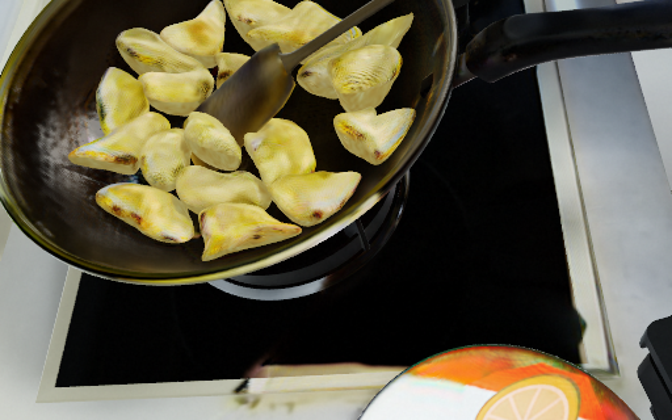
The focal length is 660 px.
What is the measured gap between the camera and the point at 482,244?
20.16 inches

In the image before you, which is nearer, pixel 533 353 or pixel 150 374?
pixel 533 353

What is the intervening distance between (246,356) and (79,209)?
0.16 m

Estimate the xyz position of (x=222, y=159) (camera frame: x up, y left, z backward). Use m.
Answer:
(0.036, 0.081, -0.474)

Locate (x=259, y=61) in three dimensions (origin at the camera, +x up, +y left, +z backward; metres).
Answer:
(0.110, 0.057, -0.490)

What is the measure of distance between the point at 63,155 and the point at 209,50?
0.464 feet

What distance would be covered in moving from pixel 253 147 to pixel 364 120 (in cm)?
8.4

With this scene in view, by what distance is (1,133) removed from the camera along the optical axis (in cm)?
46.5

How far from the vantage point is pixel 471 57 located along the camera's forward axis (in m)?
0.41

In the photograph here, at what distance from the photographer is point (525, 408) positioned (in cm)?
44.3

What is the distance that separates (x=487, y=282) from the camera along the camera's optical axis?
0.50m

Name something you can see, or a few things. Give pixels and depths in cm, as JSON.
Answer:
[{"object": "spatula", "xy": [251, 96], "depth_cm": 49.0}]

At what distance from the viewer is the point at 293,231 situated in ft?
1.47

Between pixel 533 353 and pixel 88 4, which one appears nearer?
pixel 533 353

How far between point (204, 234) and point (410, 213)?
0.18m

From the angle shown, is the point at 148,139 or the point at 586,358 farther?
the point at 148,139

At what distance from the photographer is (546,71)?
586 mm

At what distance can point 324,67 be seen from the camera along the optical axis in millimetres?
502
